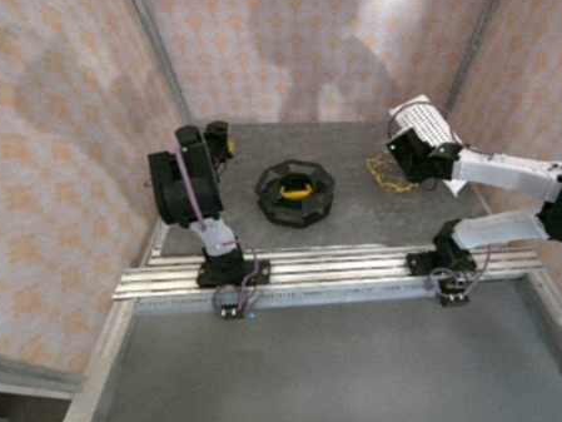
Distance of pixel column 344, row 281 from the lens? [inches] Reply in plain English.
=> It's roughly 29.0 inches from the lens.
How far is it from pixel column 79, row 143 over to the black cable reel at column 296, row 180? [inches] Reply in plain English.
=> Somewhere around 23.0 inches.
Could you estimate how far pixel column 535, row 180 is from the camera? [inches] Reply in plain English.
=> The camera is 15.9 inches from pixel column 535, row 180.
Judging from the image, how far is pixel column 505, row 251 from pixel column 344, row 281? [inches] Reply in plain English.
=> My estimate is 20.8 inches.
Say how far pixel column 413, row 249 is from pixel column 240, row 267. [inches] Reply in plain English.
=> Just about 20.9 inches.
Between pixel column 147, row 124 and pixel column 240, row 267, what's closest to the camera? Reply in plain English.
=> It's pixel column 240, row 267.
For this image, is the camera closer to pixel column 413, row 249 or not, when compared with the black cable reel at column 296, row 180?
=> yes
